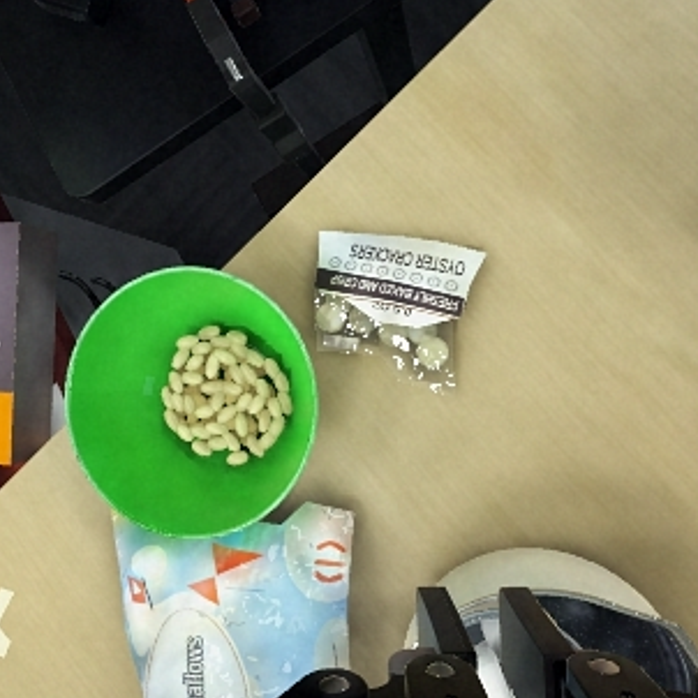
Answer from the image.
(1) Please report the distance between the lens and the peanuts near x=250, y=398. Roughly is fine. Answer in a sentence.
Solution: Relative to the camera, the peanuts near x=250, y=398 sits at a depth of 0.41m.
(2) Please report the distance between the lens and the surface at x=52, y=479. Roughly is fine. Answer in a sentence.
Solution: Relative to the camera, the surface at x=52, y=479 sits at a depth of 0.46m.
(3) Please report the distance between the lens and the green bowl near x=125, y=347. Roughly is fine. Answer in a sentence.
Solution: Relative to the camera, the green bowl near x=125, y=347 sits at a depth of 0.41m.
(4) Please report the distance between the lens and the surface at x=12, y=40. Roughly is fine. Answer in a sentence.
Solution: Relative to the camera, the surface at x=12, y=40 sits at a depth of 0.48m.
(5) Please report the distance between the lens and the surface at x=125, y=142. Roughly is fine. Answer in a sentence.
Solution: Relative to the camera, the surface at x=125, y=142 sits at a depth of 0.47m.
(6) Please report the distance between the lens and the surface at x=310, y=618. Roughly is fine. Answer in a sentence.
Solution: Relative to the camera, the surface at x=310, y=618 sits at a depth of 0.38m.
